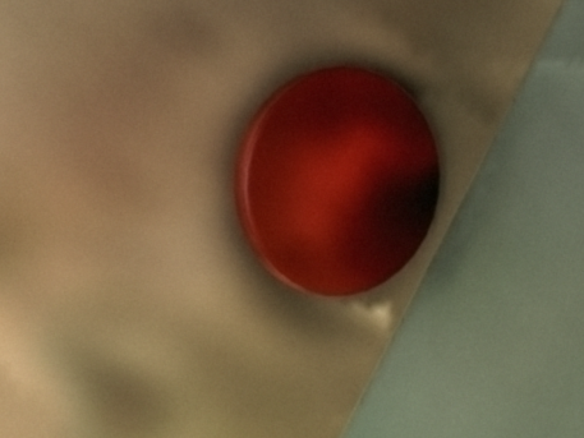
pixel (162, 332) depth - 13.2 inches.
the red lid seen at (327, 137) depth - 13.6 inches.
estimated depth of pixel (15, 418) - 12.4 inches.
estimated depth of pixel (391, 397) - 14.2 inches.
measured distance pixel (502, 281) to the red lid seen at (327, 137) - 2.8 inches.
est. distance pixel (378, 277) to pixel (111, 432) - 3.8 inches.
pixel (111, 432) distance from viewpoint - 13.0 inches.
